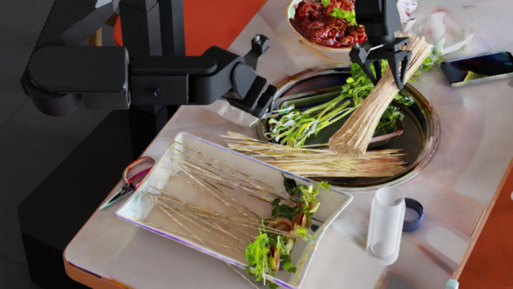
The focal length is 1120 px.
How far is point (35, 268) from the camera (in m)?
2.944
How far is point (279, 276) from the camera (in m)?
2.129
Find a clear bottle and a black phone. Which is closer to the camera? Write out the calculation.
Clear bottle: pixel (393, 221), depth ≈ 206.3 cm
Black phone: pixel (487, 65), depth ≈ 255.8 cm
Compare the depths: 206.3 < 255.8
Closer: clear bottle
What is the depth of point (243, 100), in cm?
206.4
